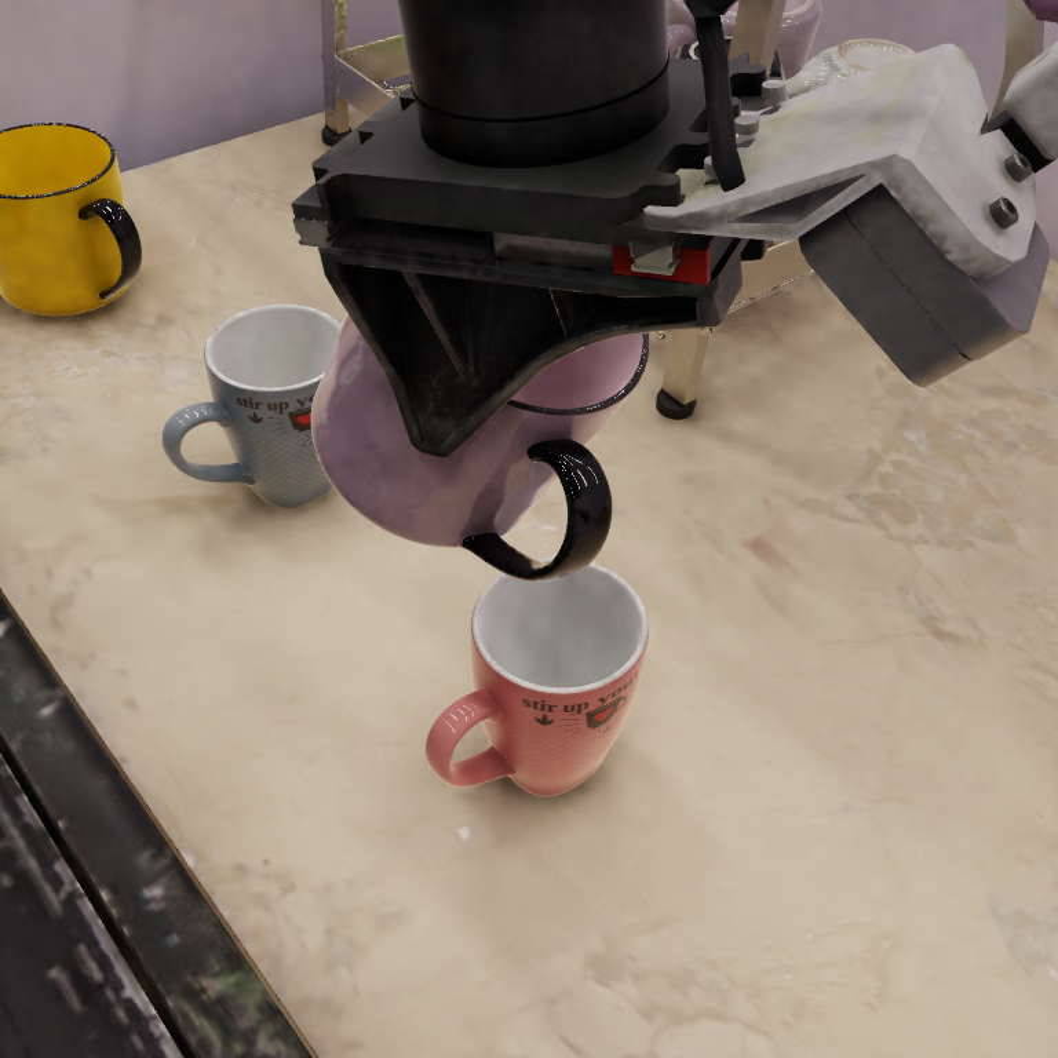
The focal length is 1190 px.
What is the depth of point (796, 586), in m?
0.609
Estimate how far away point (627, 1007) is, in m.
0.451
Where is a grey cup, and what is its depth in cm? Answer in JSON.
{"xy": [269, 391], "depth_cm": 55.9}
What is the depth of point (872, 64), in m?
0.734
